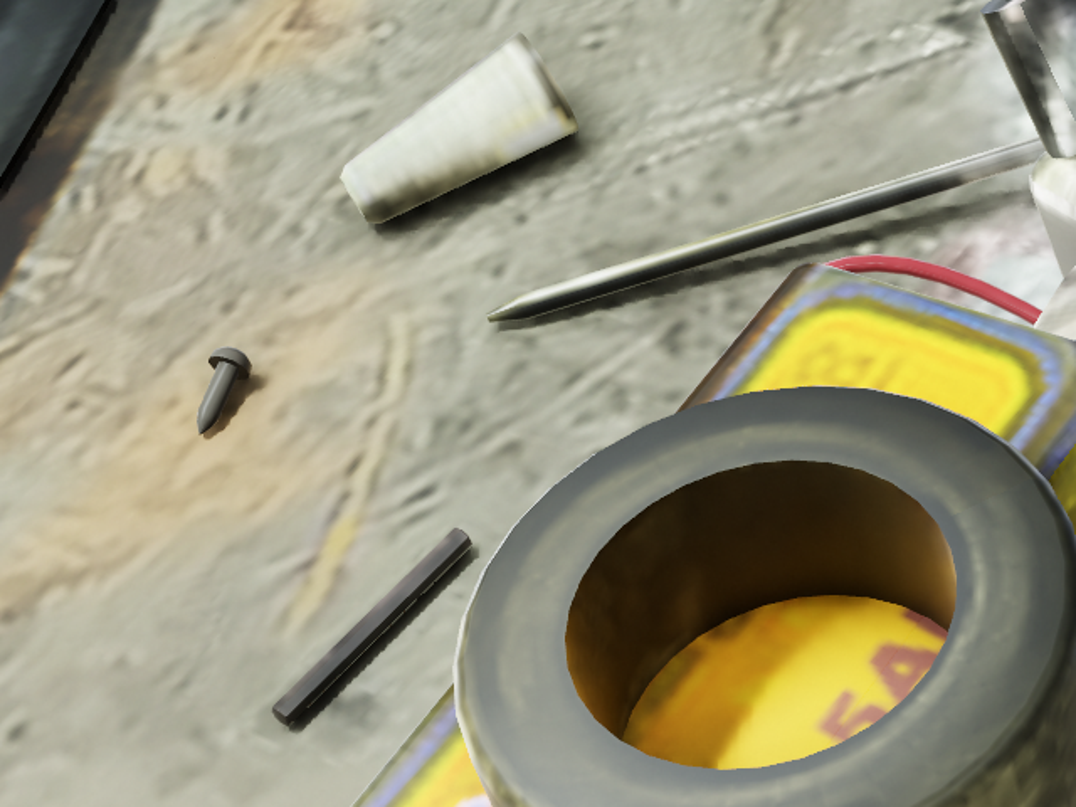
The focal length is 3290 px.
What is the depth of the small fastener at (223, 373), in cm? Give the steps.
True span ~ 1.3 cm
Edges: (196, 413), (240, 350)
Span in pixels = sqrt((240 - 196)**2 + (413 - 350)**2) = 77 px
Depth = focal length * true span / span in pixels = 3290 * 1.3 / 77 = 55.5 cm
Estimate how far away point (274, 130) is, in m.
0.596
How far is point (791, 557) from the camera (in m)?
0.300
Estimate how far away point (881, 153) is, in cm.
54.7
